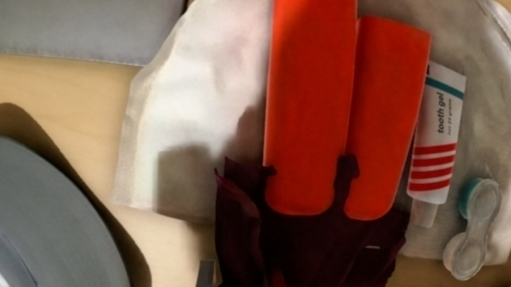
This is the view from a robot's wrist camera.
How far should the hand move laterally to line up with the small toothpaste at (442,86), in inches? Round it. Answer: Probably 4 inches to the right.
